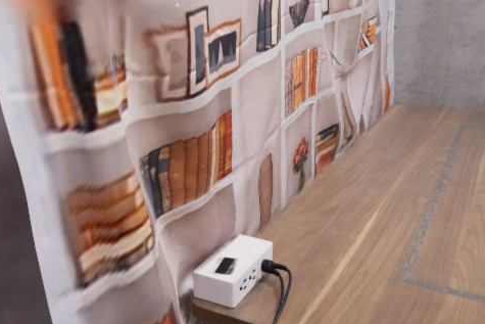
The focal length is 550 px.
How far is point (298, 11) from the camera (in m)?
1.038
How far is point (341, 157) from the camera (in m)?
1.437
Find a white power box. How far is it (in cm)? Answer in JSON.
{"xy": [219, 286], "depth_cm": 79.0}
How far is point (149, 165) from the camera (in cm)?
68.7
